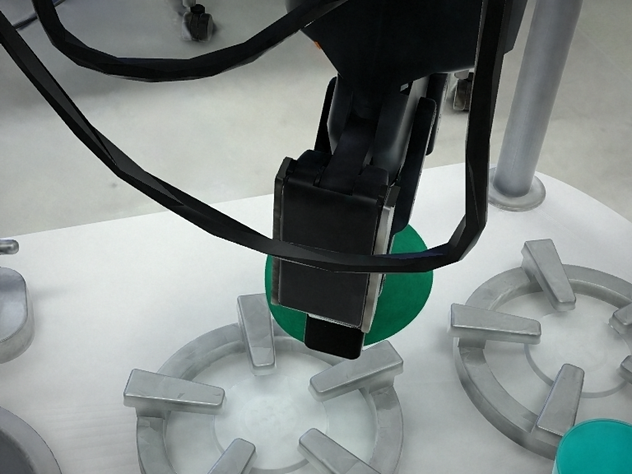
Identify whichever of the spot at (550, 200) and the spot at (169, 473) lies farther from the camera.
A: the spot at (169, 473) B: the spot at (550, 200)
B
What distance is the spot at (307, 174) from the camera at?
A: 11.9 cm B: 48.6 cm C: 24.1 cm
C
The spot at (220, 284) from the spot at (169, 473), distance?
A: 5.7 cm B: 20.4 cm C: 8.7 cm D: 13.3 cm
D
The spot at (220, 284) is it farther from camera than the spot at (192, 21)?
A: No B: Yes
A
Quick one: depth of the spot at (373, 57)?
A: 24.4 cm B: 47.8 cm C: 6.4 cm D: 12.5 cm
A
